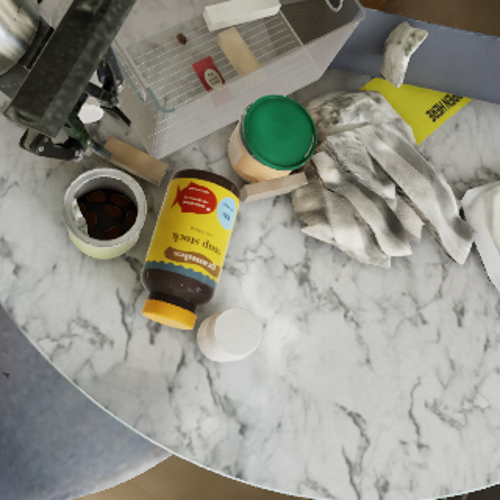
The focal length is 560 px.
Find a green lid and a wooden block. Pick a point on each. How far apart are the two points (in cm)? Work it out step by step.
Green lid: at (272, 141), depth ≈ 60.9 cm
Wooden block: at (132, 163), depth ≈ 64.1 cm
Difference in the image plane ≈ 15.7 cm
Depth difference = 64.1 - 60.9 = 3.2 cm
Straight-line distance = √(difference in the image plane² + depth difference²) = √(15.7² + 3.2²) = 16.0 cm
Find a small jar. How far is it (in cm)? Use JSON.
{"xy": [255, 169], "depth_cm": 63.1}
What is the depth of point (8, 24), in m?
0.432
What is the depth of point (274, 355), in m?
0.626
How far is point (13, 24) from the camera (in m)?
0.435
